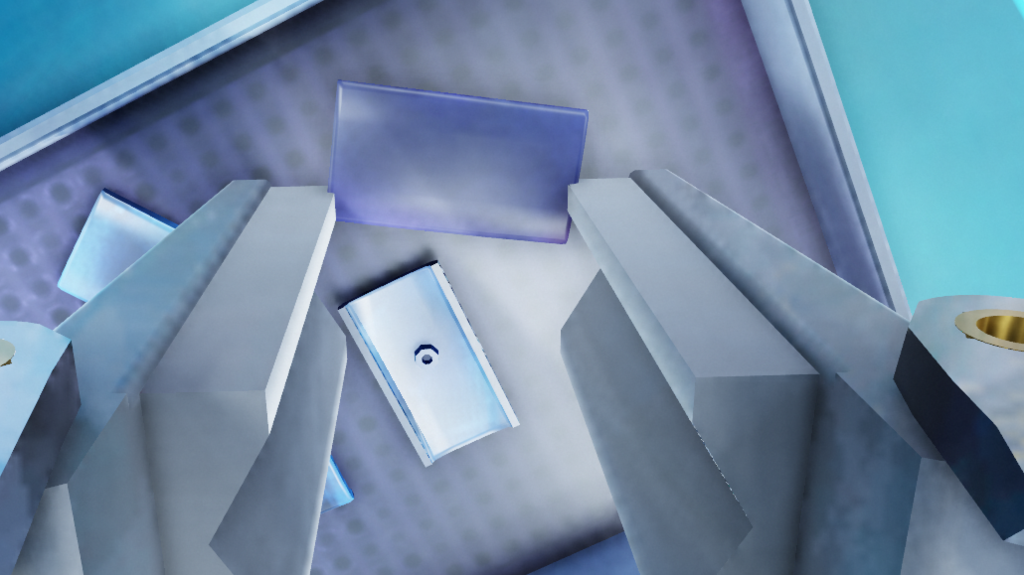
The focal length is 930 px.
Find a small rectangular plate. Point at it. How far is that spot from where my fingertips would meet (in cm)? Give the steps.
Where the fingertips would meet: pixel (452, 274), depth ≈ 10.9 cm
Small rectangular plate: pixel (483, 159), depth ≈ 10.2 cm
Forward = object depth - fingertip depth = 10.2 - 10.9 = -0.7 cm
Right of the fingertips ≈ 0.3 cm
Down from the fingertips ≈ -1.2 cm
Total distance = √(forward² + right² + down²) = √((-0.7)² + 0.3² + (-1.2)²) = 1.4 cm
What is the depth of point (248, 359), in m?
0.060
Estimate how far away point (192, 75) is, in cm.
11.9
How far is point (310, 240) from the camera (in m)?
0.085
